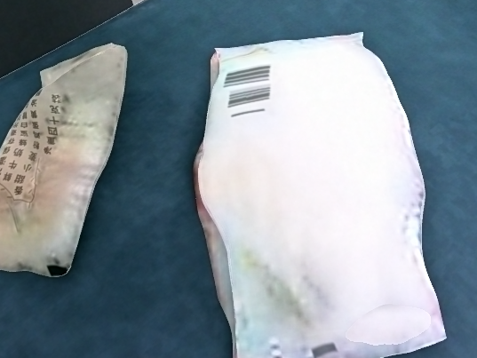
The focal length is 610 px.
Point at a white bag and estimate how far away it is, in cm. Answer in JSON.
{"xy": [352, 269], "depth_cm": 25.4}
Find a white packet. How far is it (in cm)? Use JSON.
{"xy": [64, 167], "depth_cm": 28.7}
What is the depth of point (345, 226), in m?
0.257
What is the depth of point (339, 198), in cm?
26.5
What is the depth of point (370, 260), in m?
0.256
